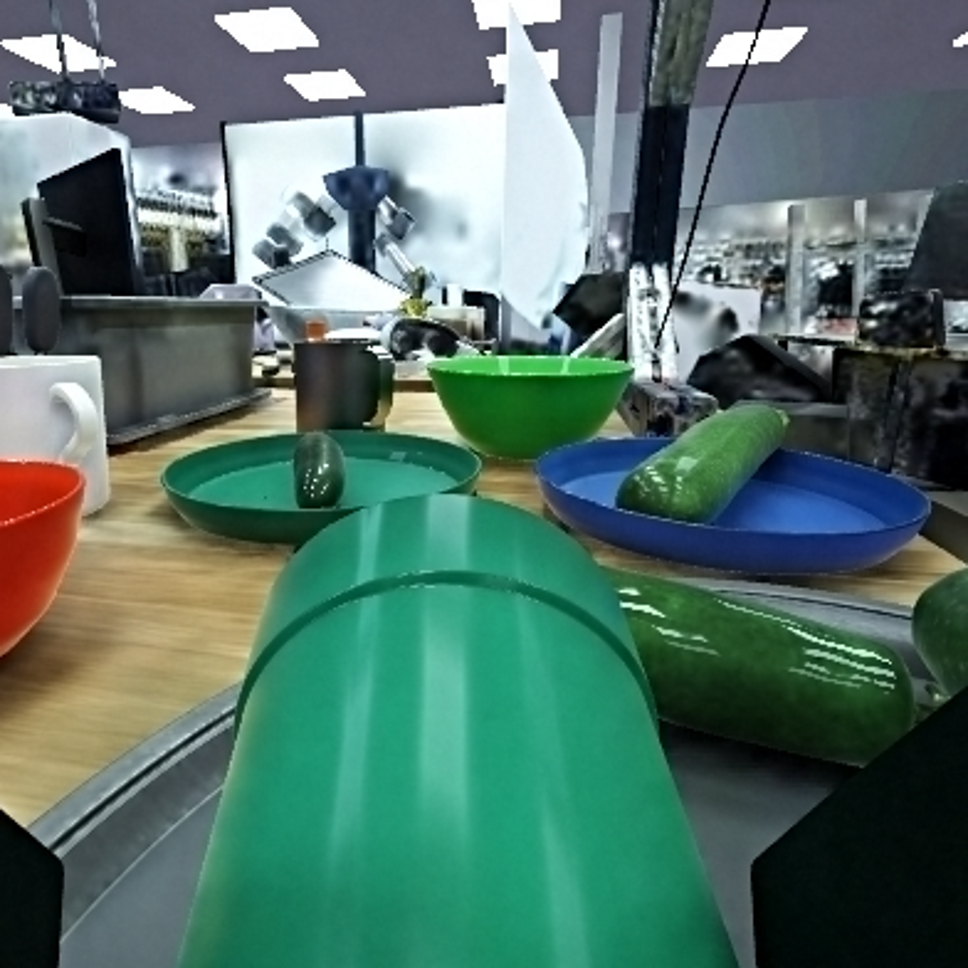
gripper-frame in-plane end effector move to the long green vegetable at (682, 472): right by 12.1 centimetres, then up by 6.8 centimetres
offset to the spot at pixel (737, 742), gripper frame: right by 8.4 centimetres, then down by 1.2 centimetres, then forward by 9.3 centimetres
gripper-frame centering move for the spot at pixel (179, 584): left by 9.7 centimetres, then up by 2.1 centimetres
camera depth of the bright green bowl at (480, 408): 42.6 centimetres
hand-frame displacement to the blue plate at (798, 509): right by 21.1 centimetres, then up by 5.5 centimetres, then forward by 26.3 centimetres
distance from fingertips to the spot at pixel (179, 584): 21.2 centimetres
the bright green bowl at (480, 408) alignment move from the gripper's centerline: right by 4.8 centimetres, then up by 12.8 centimetres
